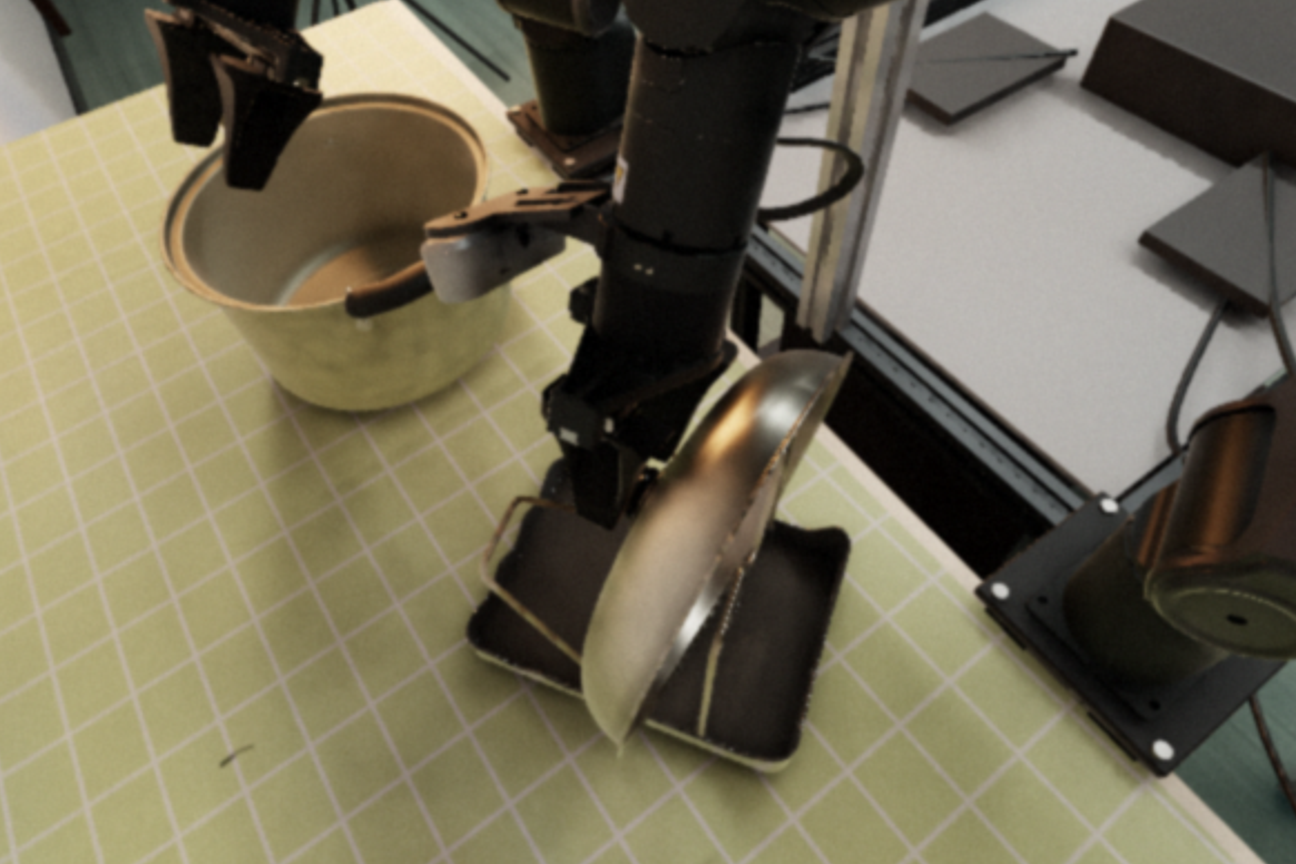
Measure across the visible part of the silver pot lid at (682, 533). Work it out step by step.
Real size ≈ 16.8 cm
Endpoints: (586, 703), (788, 349)
Size in the image = √((788 − 586)² + (703 − 349)²) = 408 px
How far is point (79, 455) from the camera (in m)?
0.560
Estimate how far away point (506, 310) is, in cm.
58.8
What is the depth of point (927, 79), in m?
0.729
